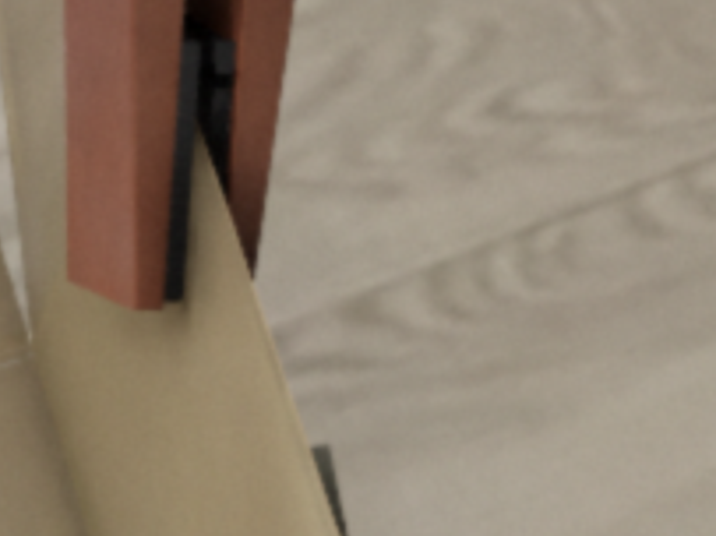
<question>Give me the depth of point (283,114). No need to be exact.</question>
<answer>2.0 meters</answer>
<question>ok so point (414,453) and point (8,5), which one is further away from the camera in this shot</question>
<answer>point (414,453)</answer>
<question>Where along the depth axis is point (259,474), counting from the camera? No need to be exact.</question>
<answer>0.7 meters</answer>
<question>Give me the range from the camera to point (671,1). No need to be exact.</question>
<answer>2.0 meters</answer>
